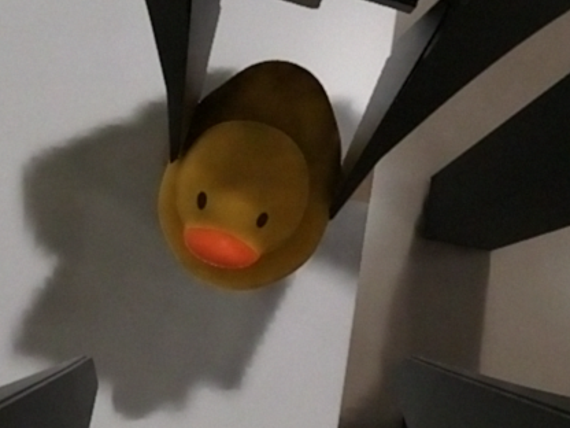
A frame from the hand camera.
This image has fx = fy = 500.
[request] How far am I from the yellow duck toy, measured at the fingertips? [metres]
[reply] Around 0.061 metres.
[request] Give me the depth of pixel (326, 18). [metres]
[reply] Around 0.319 metres.
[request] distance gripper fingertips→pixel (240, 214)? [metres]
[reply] Around 0.053 metres.
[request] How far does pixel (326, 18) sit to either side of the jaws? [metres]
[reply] Right: 0.064 metres.
